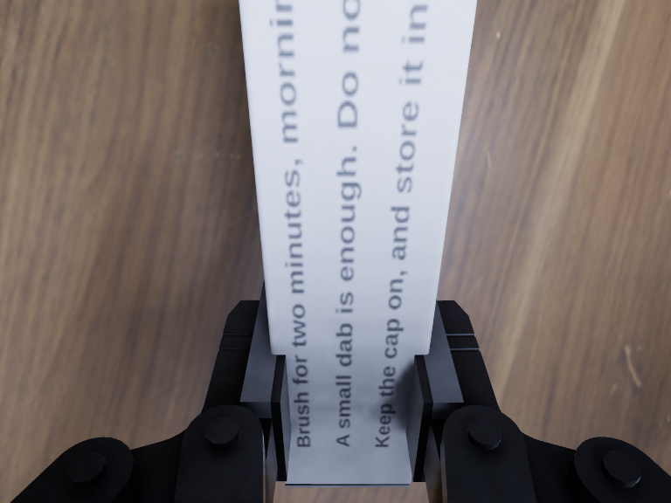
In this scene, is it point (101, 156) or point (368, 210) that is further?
point (101, 156)

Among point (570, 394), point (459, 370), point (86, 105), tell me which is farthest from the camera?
point (570, 394)

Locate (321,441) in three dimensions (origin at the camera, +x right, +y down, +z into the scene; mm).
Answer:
(-3, 39, 112)

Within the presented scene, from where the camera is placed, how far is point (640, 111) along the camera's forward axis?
23.5 centimetres

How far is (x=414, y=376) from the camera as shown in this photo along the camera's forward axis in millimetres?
98

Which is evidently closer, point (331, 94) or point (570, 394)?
point (331, 94)

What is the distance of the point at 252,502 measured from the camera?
73 mm

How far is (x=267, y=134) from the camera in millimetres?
74

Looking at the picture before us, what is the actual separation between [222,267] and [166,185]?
41 millimetres

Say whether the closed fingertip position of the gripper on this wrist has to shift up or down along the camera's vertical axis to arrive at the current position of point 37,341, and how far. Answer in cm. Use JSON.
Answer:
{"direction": "down", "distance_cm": 2.1}

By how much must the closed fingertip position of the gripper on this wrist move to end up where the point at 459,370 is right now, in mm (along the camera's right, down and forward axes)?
(20, 5, -20)

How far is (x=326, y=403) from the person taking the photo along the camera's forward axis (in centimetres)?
10.5

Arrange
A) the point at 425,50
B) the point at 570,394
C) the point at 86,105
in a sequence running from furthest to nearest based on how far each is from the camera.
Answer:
the point at 570,394, the point at 86,105, the point at 425,50

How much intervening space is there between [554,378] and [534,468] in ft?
0.596

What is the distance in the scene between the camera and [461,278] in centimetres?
24.0

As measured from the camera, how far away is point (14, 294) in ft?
0.751

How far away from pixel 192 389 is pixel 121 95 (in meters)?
0.128

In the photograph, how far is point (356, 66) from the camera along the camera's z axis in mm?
69

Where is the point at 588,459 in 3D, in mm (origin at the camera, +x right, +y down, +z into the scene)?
(37, 30, 79)

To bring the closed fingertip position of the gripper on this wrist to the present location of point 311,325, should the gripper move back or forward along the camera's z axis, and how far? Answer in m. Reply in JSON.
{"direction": "back", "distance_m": 0.026}

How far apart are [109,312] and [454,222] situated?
154mm

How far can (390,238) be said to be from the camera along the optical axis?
0.084m

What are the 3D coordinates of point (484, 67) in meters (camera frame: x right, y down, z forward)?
(0.063, -0.077, 0.228)

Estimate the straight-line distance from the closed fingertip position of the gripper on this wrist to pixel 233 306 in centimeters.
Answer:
12.5

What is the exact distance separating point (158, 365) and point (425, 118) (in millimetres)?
199

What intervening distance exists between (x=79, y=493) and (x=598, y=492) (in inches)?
2.80

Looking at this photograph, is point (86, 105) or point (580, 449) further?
point (86, 105)
